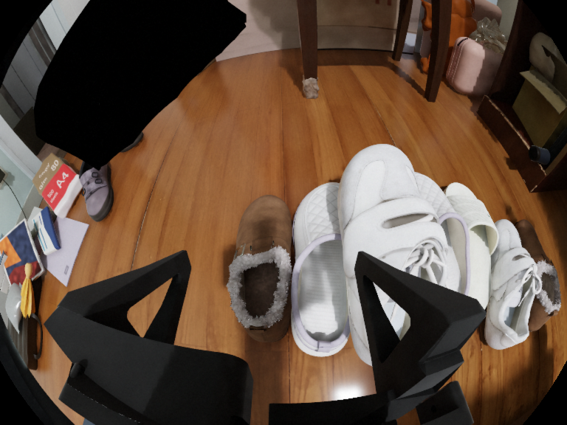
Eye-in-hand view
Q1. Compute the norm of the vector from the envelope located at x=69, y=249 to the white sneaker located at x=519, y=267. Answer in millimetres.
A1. 1042 millimetres.

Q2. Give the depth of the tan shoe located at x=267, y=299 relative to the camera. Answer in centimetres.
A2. 30.6 centimetres.

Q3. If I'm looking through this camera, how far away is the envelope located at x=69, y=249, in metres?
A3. 0.430 metres.

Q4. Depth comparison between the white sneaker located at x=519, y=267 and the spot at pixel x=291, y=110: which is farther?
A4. The spot at pixel x=291, y=110.

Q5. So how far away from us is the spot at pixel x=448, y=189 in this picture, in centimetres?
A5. 34.9 centimetres.

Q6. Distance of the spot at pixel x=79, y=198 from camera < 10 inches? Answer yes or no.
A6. No.

